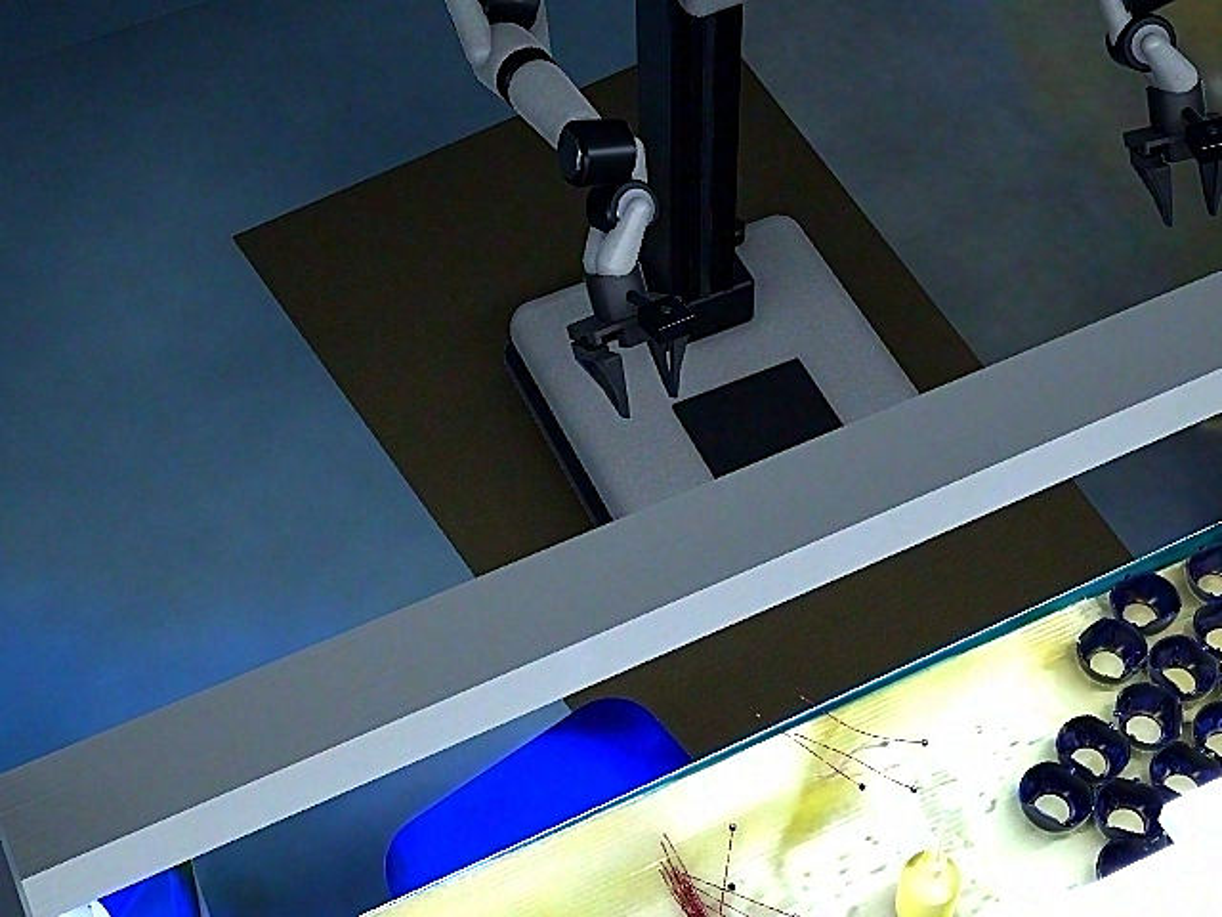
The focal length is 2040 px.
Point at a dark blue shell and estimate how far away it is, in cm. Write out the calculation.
Location: (1032, 788)
Edges: (1028, 770), (1082, 824)
Size in pixels = √((1082 - 1028)² + (824 - 770)²) = 76 px
True size ≈ 6.8 cm
Distance from the camera = focal length · true size / size in pixels = 2040 · 6.8 / 76 = 182.5 cm
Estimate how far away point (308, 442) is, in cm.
306.7
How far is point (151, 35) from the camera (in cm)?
363.6
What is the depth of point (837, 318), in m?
2.94
